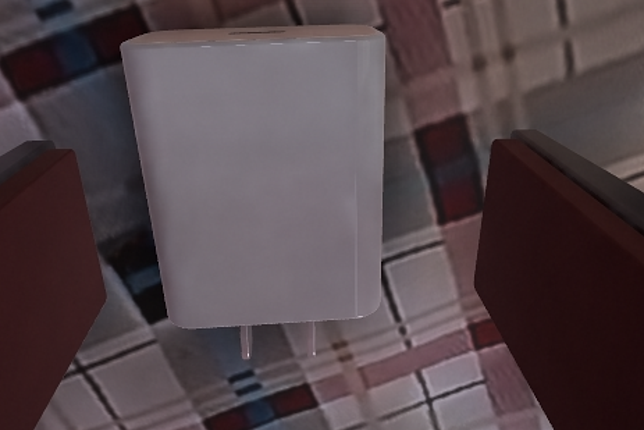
Q: So if I just push forward from here, do I pass within 2 inches of the spot at (437,162)? Return a boolean.
A: True
Q: Gripper-to-spot at (221,376) alignment offset, please. Roughly is fine.
A: Left by 1 inch, down by 2 inches.
Q: Tell me which is closer to the gripper: the white phone charger at (237,125) or the spot at (508,21).
A: The white phone charger at (237,125).
Q: Ignoring left-right and up-down, how far ahead of the fingers along the approach axis is the spot at (437,162)? Roughly is fine.
A: 1 inch.
Q: What is the projected distance from the fingertips to the spot at (221,376) along the approach direction? Roughly is fine.
A: 1 inch.
